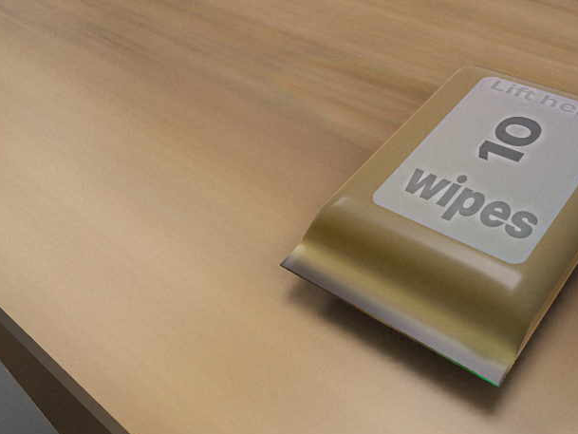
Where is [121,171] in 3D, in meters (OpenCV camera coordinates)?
(-0.071, -0.019, 0.286)

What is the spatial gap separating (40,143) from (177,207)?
3.34 inches

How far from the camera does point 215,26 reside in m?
0.361

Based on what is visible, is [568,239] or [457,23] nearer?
[568,239]

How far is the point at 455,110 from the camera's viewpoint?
0.241 metres

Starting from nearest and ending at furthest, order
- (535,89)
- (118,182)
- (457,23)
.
(535,89) → (118,182) → (457,23)

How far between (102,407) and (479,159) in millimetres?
145

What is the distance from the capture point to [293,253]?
8.77 inches

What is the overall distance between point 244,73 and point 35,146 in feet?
0.337

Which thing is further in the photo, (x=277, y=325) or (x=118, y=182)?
(x=118, y=182)

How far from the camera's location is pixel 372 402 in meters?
0.198

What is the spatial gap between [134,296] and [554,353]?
0.140 m

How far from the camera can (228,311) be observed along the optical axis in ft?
0.749

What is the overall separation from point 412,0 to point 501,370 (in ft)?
0.761

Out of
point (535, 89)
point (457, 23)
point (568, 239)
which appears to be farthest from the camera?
point (457, 23)

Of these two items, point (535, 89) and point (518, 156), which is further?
point (535, 89)

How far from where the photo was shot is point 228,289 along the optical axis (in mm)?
235

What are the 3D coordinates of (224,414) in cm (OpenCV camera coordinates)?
(-1.9, 5.9, 20.2)

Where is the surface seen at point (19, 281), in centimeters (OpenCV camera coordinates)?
(-10.0, 2.4, 24.9)

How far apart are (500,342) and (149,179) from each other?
158 mm

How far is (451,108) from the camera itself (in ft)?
0.796

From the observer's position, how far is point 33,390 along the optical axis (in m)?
0.811

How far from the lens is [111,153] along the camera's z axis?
11.63 inches
